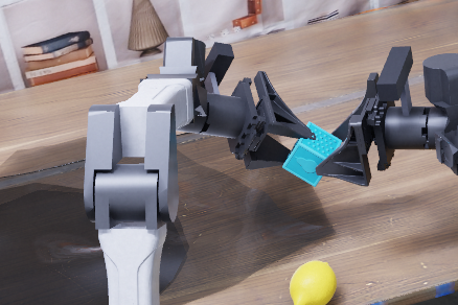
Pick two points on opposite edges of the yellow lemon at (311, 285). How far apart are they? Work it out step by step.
Actual size ≈ 6.4 cm
Endpoints: (289, 285), (336, 285)
Apparent size = 336 − 289 = 47 px
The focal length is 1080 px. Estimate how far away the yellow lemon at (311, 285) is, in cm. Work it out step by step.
Distance from the camera = focal length × actual size ÷ apparent size = 1080 × 6.4 ÷ 47 = 147.1 cm
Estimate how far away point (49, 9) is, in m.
1.883
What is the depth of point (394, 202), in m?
1.641
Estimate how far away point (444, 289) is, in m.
1.505
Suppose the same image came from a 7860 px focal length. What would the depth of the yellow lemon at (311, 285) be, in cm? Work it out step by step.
Distance from the camera = focal length × actual size ÷ apparent size = 7860 × 6.4 ÷ 47 = 1070.3 cm
